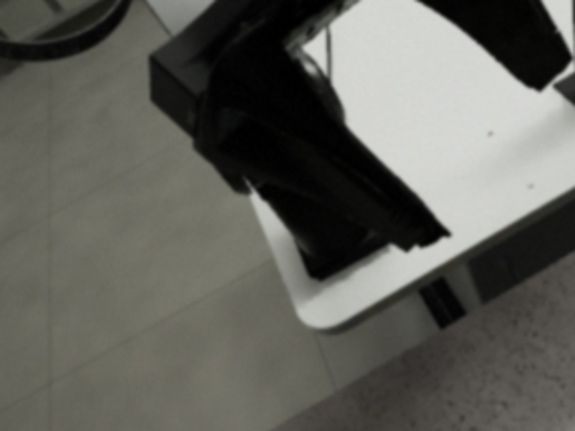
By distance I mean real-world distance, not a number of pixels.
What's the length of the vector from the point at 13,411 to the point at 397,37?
161.4 centimeters
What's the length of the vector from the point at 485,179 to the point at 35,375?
169.3 centimeters
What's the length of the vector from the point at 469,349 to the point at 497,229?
19.6 centimeters
